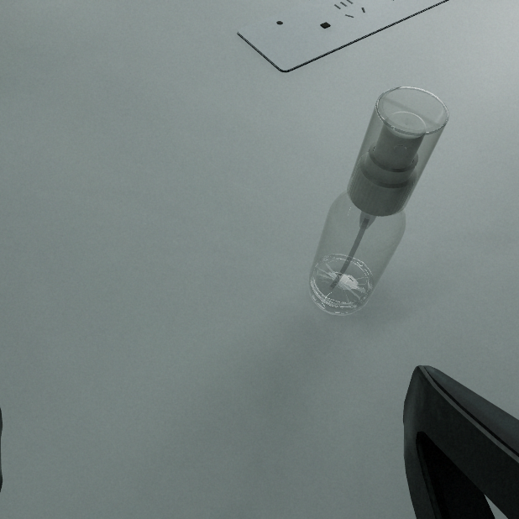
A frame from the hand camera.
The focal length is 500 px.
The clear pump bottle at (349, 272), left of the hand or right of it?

right

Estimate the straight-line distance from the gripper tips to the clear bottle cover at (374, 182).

Roughly 4.5 inches.

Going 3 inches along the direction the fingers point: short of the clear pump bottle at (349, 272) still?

Yes.

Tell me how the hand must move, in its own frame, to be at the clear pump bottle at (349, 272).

You'd move 2.6 inches to the right, 1.7 inches down and 4.4 inches forward.

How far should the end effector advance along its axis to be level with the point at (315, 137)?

About 9.8 inches, forward only.

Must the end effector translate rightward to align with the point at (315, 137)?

Yes.

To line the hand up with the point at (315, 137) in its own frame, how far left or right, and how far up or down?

Aligning the claw with the point at (315, 137) in the gripper's frame takes 3.0 inches to the right and 1.0 inches down.

